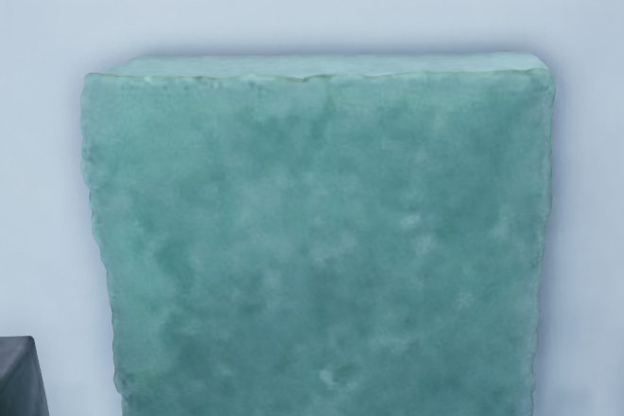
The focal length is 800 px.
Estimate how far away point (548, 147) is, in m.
0.103
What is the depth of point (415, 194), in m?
0.105
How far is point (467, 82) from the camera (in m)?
0.099
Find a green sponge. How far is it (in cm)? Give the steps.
Pixel: (267, 260)
Opposite edges: (100, 252), (543, 252)
Apparent size = 543 - 100 = 443 px
Physical size ≈ 6.0 cm
Distance from the camera = focal length * physical size / apparent size = 800 * 6.0 / 443 = 10.8 cm
